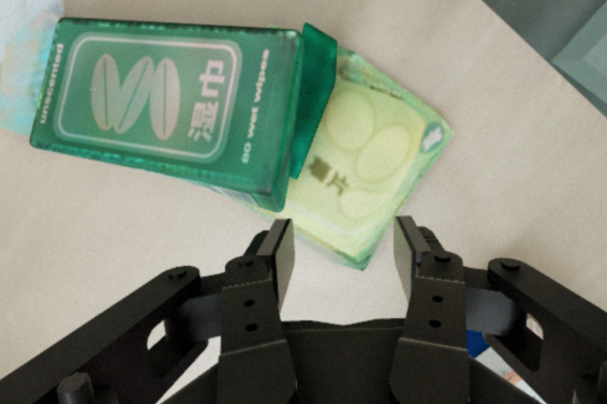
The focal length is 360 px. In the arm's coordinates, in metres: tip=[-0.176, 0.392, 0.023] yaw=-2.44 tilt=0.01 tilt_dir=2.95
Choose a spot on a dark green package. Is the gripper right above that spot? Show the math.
Dark green package: pixel (196, 118)
Where the gripper would land: (342, 186)
Gap right in the image ≈ -0.079 m
Gap up in the image ≈ 0.049 m
Image right, in the arm's axes = (cos(yaw), sin(yaw)) = (cos(-2.44), sin(-2.44)) = (-0.764, -0.645)
Image up, in the arm's axes = (-sin(yaw), cos(yaw)) = (0.645, -0.764)
Move = gap right × image right + gap up × image up = -0.079 × (-0.764, -0.645) + 0.049 × (0.645, -0.764) = (0.092, 0.014) m
Target = tip + move = (-0.176, 0.392) + (0.092, 0.014) = (-0.084, 0.406) m
Length of the move = √(0.092² + 0.014²) = 0.093 m
Lined up (within 0.02 m)? 0.093 ≥ 0.02, so no
